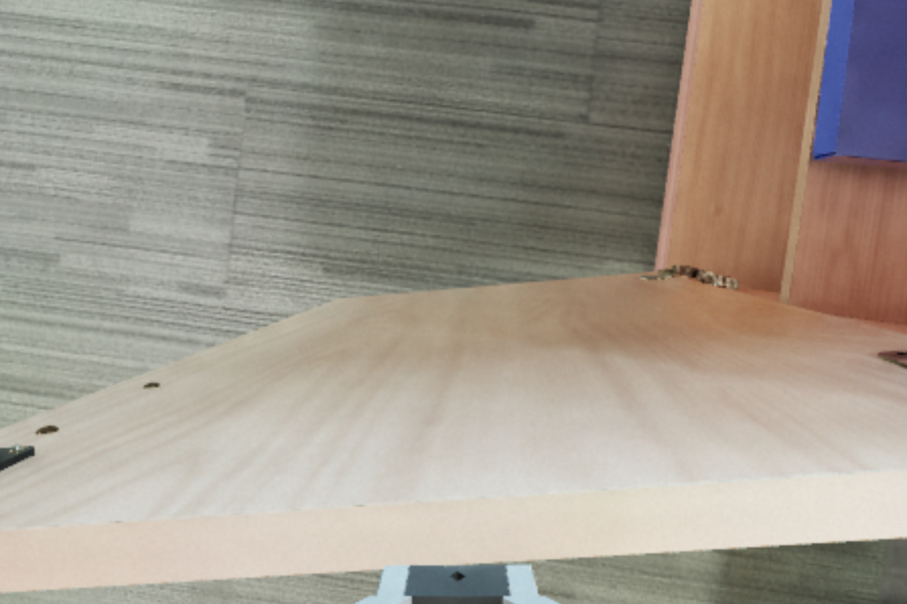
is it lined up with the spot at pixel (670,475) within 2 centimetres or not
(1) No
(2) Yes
1
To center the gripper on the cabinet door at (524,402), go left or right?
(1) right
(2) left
1
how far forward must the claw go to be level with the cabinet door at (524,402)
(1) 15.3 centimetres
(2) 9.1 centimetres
1
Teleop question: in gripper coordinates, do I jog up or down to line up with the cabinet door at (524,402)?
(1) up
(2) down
1
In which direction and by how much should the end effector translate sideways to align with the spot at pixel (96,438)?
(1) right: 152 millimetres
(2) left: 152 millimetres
2
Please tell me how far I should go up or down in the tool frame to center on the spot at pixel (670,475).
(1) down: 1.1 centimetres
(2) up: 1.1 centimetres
2
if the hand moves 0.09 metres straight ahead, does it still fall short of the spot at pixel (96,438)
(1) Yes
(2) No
1
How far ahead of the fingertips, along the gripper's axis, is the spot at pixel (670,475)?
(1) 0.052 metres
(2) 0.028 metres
1
